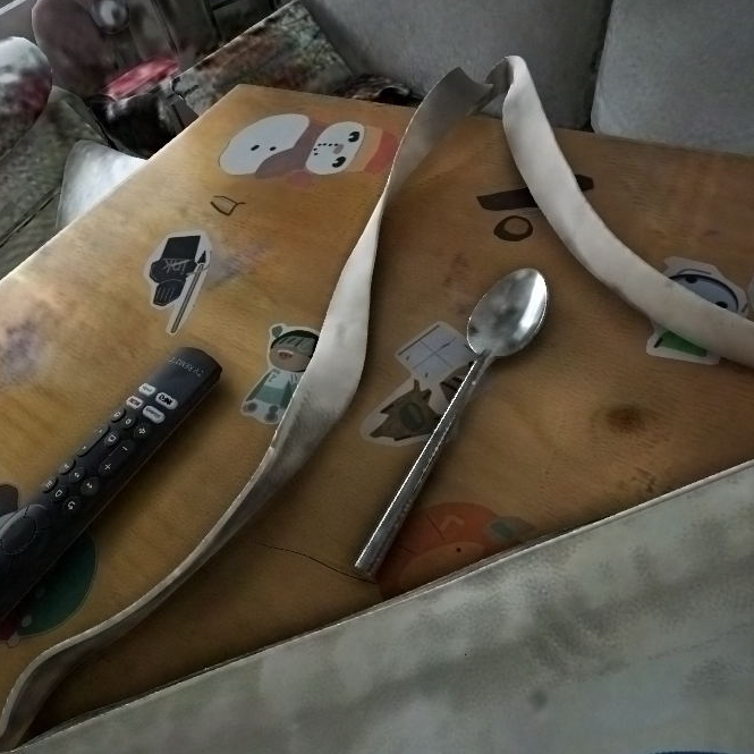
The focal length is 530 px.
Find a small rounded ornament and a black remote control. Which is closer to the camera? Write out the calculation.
Small rounded ornament: at (115, 13), depth ≈ 155.1 cm
Black remote control: at (13, 547), depth ≈ 22.7 cm
Depths: 22.7 < 155.1
Closer: black remote control
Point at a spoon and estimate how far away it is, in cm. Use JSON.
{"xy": [519, 314], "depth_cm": 25.1}
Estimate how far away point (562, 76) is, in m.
1.071
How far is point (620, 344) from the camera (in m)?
0.234
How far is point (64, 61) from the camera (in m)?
1.552
